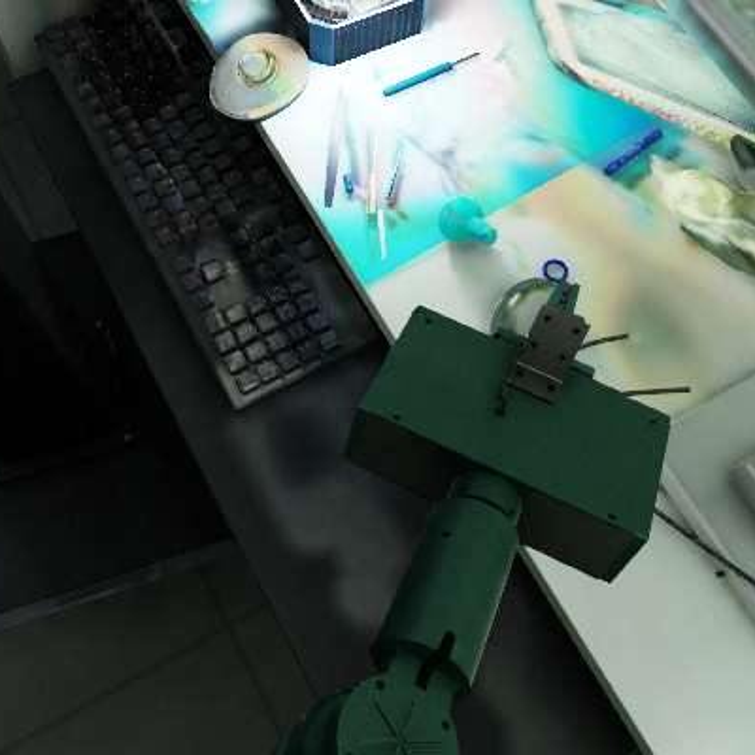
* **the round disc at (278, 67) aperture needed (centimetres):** 8.5
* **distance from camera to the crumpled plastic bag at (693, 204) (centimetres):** 70.8
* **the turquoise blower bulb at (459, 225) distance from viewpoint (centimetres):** 66.9
